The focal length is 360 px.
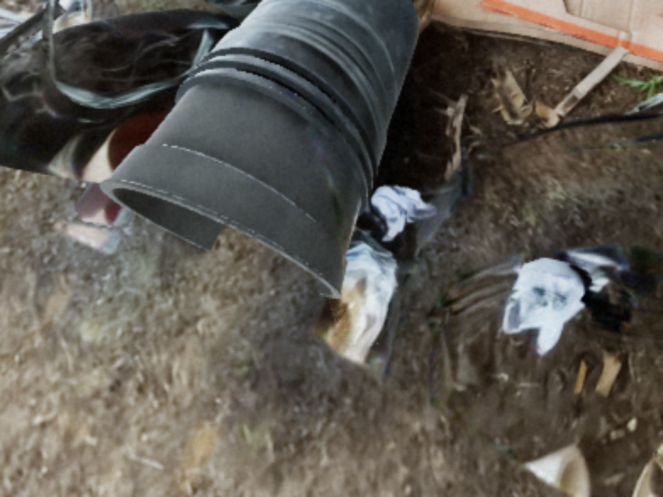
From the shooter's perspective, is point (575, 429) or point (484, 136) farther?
point (484, 136)

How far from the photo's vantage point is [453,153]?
1.052 ft

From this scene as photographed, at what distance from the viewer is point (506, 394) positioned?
277 millimetres

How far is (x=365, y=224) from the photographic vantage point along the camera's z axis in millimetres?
316

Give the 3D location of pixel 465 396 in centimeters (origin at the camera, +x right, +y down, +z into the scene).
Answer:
(11.3, 12.0, 27.9)

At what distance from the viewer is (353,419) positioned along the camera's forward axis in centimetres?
28.9

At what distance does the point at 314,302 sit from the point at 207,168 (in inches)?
6.02

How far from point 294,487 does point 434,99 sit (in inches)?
14.38

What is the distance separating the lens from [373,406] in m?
0.288

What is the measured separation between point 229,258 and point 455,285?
0.652ft

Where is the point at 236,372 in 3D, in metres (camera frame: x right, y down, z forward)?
(-0.072, 0.102, 0.314)

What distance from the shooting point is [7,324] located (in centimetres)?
35.9

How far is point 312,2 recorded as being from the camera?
23.6 cm

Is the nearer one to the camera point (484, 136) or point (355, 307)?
point (355, 307)

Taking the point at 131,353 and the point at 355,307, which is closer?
the point at 355,307

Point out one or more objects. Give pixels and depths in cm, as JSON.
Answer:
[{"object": "crumpled white tissue", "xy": [390, 211], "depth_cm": 30.6}]

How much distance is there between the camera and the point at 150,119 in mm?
311

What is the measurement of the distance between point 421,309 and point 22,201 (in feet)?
1.232
